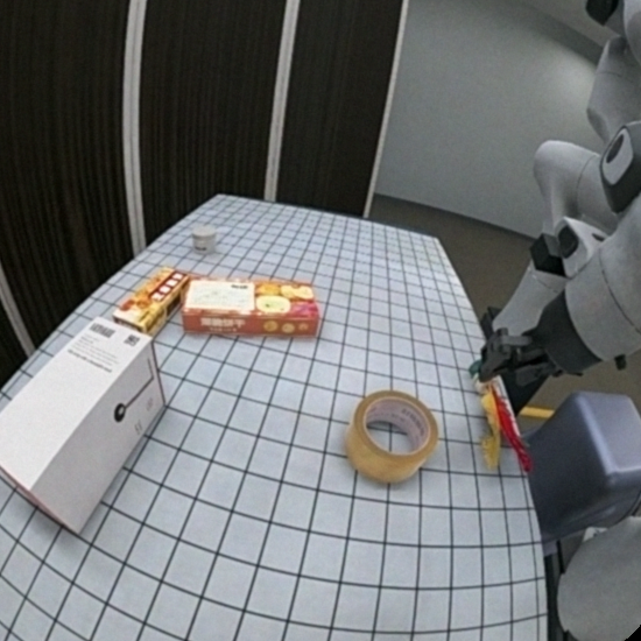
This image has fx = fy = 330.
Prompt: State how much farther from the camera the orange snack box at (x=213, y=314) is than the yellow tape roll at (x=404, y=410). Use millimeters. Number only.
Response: 68

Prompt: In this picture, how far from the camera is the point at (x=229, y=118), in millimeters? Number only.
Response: 1003

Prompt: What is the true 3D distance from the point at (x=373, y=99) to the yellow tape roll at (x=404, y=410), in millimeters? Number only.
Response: 1413

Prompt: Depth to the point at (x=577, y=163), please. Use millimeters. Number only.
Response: 367

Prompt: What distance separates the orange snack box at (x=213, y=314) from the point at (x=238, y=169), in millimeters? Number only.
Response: 958

